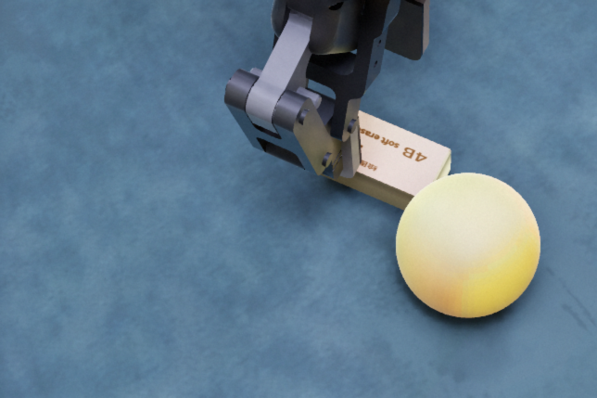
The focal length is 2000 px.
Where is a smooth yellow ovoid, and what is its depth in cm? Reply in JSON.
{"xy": [482, 229], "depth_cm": 67.4}
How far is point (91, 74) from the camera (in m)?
0.763
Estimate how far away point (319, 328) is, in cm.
70.9
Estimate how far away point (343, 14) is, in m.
0.611
